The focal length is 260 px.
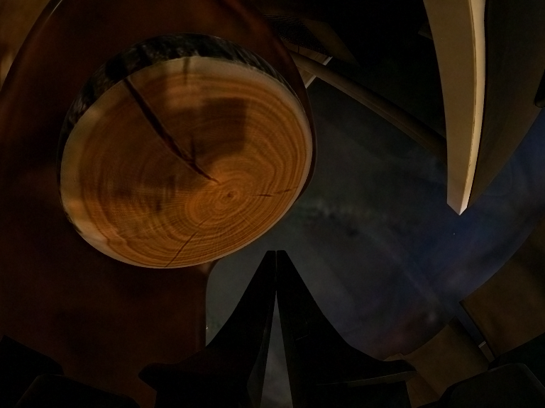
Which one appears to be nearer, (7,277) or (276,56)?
(7,277)

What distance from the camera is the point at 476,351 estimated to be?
308 millimetres

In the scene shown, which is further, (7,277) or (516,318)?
(516,318)

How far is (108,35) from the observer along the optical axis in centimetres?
21.4

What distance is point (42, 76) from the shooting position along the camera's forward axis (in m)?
0.189

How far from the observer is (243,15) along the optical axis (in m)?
0.275

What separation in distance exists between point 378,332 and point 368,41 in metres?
0.648

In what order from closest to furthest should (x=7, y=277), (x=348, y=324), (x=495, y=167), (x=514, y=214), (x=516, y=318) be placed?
1. (x=7, y=277)
2. (x=516, y=318)
3. (x=495, y=167)
4. (x=514, y=214)
5. (x=348, y=324)

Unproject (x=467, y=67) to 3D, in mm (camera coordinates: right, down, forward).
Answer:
(131, -92, 125)

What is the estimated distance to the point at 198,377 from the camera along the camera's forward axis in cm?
4.9

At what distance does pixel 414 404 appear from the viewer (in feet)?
1.233

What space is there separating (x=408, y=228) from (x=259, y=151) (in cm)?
42.3

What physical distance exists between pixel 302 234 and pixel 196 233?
42.5cm

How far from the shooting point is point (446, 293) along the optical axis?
18.13 inches

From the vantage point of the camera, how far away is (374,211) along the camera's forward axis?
622 mm

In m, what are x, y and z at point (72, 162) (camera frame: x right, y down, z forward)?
(-0.214, -0.045, 0.222)

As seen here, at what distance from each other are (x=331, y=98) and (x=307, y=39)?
0.265 m

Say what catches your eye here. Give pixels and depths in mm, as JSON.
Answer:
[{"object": "round log print cushion", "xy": [225, 159], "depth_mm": 309}]
